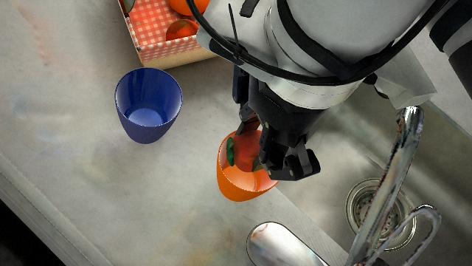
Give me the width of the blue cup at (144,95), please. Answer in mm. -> Approx. 80mm.
